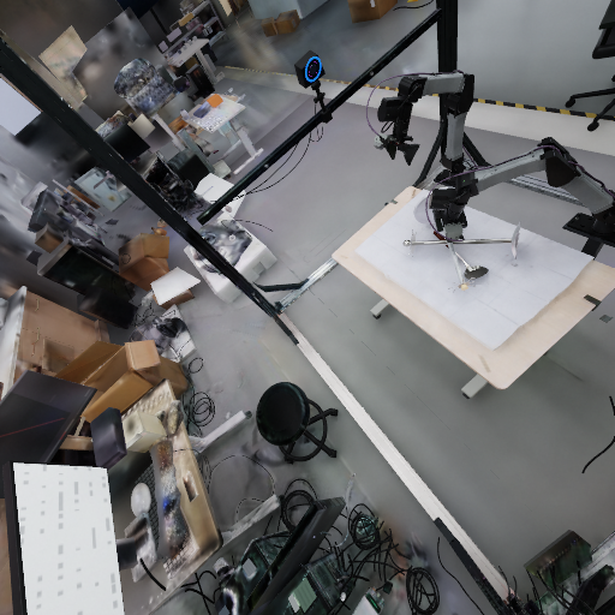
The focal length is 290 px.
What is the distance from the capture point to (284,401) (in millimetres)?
1456

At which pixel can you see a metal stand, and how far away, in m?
[514,249], 1.060 m

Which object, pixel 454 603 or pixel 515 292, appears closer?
pixel 515 292

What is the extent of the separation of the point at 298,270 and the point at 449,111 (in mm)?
1567

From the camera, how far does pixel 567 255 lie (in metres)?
1.063

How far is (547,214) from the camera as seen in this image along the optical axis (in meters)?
1.853

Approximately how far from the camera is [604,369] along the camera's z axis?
136.4 cm

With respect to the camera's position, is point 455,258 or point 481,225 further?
point 481,225

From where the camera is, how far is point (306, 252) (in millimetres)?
2572

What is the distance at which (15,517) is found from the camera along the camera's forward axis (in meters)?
0.906

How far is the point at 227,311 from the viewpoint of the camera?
2610 mm

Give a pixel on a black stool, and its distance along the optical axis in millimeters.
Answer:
(284, 419), 1409 millimeters

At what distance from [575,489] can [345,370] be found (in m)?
1.170

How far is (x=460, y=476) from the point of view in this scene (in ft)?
4.537

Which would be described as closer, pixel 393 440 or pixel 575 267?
pixel 575 267

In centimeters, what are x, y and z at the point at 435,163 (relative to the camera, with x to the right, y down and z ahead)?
(111.0, -124.5, 247.5)

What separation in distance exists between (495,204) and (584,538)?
1901 mm

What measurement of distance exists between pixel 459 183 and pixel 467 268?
366 millimetres

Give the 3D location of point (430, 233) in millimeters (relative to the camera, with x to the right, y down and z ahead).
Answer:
(585, -351, 1356)
